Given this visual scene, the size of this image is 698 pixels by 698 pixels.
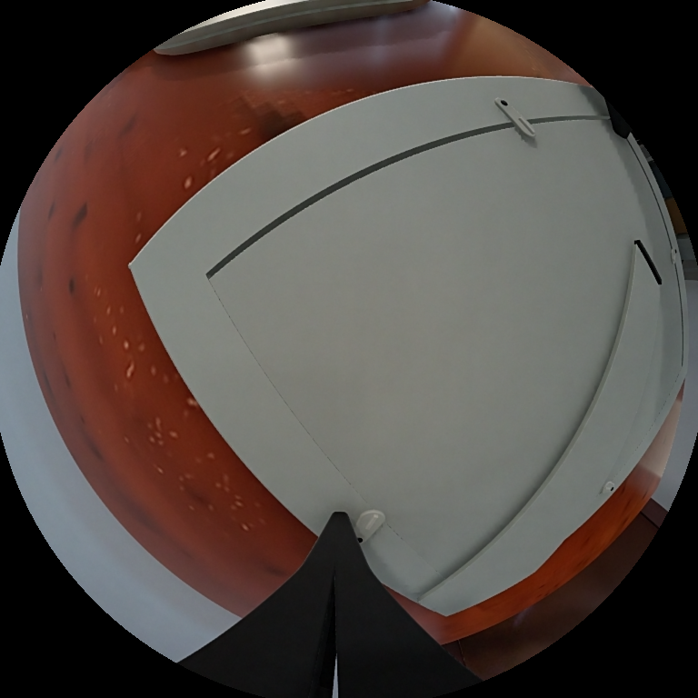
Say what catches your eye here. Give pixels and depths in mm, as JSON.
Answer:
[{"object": "grey rectangular backing board", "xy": [552, 315], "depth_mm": 60}]

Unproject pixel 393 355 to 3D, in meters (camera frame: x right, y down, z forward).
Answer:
(0.012, 0.002, 0.062)

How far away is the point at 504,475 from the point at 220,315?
10.8 centimetres

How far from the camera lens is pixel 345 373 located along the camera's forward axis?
0.063m

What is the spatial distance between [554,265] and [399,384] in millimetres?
65

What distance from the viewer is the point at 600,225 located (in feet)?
0.175

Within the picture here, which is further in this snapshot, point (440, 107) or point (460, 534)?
point (460, 534)

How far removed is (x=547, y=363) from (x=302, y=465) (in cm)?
8.5

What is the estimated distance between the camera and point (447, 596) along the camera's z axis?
0.078m

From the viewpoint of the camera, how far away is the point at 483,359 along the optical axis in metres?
0.063

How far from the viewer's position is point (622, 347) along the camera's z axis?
5.7cm

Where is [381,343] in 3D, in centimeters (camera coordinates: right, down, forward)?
(0.8, -0.1, 6.2)

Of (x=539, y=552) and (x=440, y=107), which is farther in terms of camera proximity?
(x=539, y=552)

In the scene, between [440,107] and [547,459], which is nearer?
[440,107]

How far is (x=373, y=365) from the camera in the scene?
6.3cm

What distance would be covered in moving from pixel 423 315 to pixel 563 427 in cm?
7.6

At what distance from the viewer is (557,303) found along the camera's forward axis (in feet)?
0.195

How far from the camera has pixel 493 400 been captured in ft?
0.212
